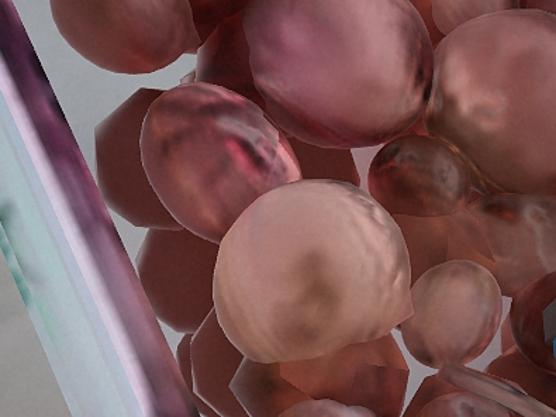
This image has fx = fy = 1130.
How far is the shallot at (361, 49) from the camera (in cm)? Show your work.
True size ≈ 4.0 cm
Edge pixels: (250, 70), (429, 37)
Size in the image = √((429 − 250)² + (70 − 37)²) = 182 px
Distance from the camera = focal length × true size / size in the image = 1130 × 4.0 / 182 = 24.8 cm
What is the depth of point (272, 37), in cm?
24.5
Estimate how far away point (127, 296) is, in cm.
17.7
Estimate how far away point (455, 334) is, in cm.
22.6
